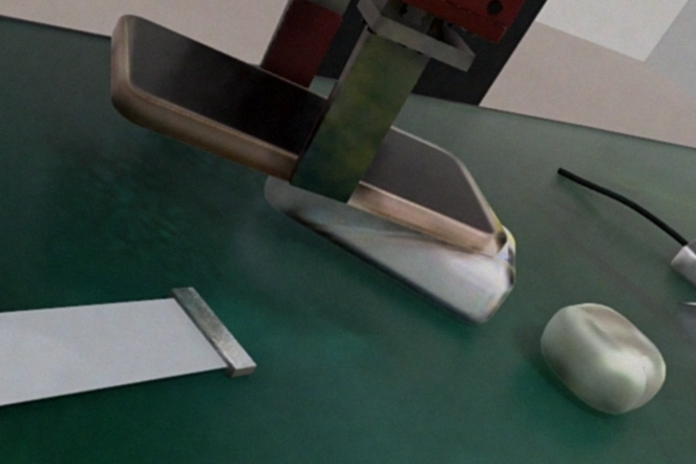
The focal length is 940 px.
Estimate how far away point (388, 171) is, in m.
0.40
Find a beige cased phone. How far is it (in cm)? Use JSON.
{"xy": [239, 102], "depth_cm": 37.6}
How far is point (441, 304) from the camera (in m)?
0.41
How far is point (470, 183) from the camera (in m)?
0.45
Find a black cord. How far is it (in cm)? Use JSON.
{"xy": [669, 232], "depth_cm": 71.5}
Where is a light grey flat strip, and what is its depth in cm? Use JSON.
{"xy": [116, 332], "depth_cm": 27.9}
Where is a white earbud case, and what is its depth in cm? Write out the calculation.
Location: (587, 364)
Edges: (557, 312), (647, 402)
Apparent size = √((647 − 557)² + (402 − 312)²) = 127 px
True size ≈ 5.5 cm
Depth = focal length × true size ÷ apparent size = 940 × 5.5 ÷ 127 = 40.7 cm
